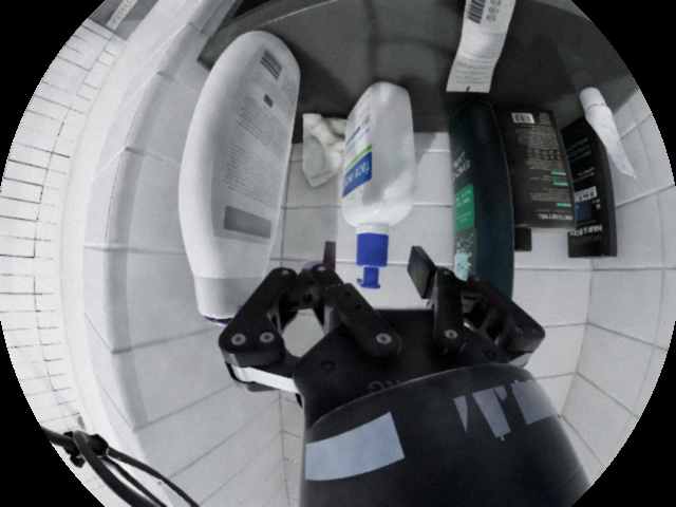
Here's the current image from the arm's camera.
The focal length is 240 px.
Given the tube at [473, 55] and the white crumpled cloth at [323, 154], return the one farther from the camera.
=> the white crumpled cloth
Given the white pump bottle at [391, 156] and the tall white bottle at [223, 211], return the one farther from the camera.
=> the white pump bottle
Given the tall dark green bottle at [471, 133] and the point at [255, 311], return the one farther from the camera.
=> the tall dark green bottle at [471, 133]
